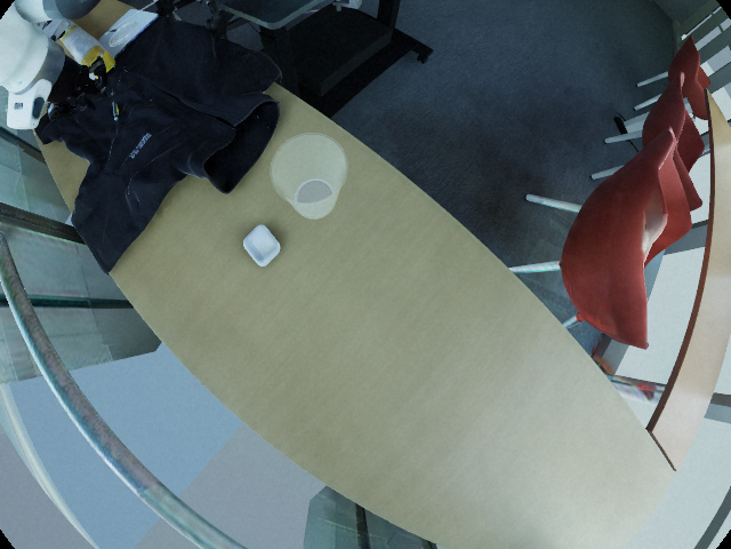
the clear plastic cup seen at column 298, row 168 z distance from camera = 40.8 cm.
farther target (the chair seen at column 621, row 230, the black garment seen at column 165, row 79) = The chair.
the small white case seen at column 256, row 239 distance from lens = 41.6 cm.
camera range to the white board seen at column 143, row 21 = 44.0 cm.
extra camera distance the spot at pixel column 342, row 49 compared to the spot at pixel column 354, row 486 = 63.0 cm.
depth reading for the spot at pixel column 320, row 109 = 109.6 cm.
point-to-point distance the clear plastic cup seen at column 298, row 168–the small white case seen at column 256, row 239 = 11.7 cm.
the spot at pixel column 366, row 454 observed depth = 41.6 cm.
